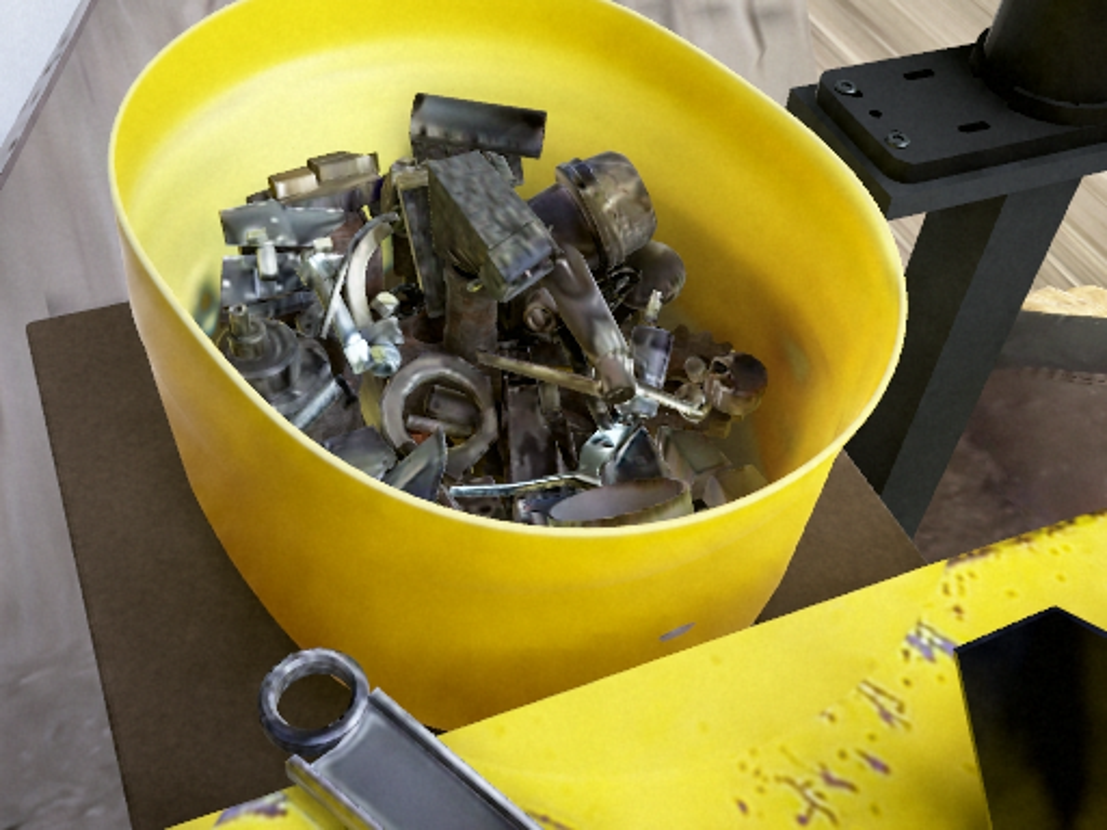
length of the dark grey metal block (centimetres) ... 5.5
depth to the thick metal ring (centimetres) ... 48.0
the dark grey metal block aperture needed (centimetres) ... 3.4
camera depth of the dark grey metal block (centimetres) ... 44.9
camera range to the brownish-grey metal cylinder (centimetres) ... 47.9
